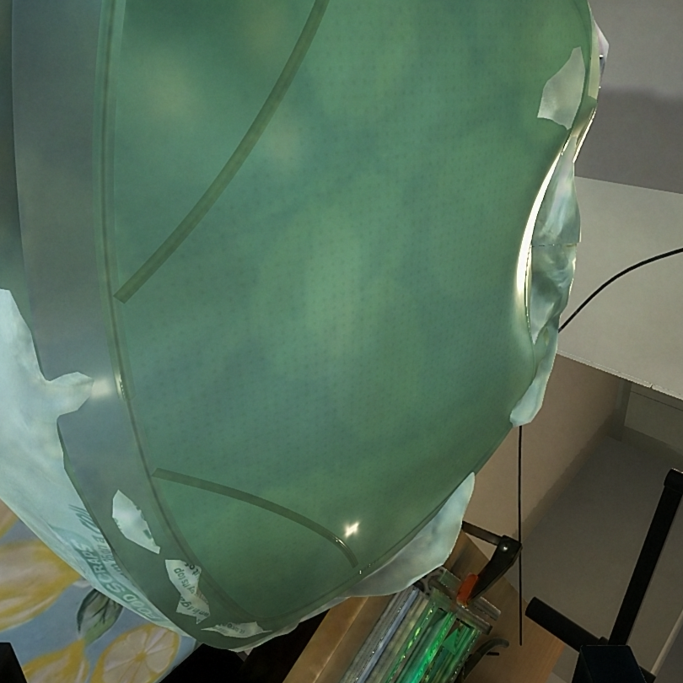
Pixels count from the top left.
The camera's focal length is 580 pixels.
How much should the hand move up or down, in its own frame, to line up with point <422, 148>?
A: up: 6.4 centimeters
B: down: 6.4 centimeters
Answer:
A
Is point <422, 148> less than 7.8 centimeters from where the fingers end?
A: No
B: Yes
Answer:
A
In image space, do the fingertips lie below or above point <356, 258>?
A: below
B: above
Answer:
A
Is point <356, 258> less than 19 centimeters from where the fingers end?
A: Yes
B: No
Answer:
A
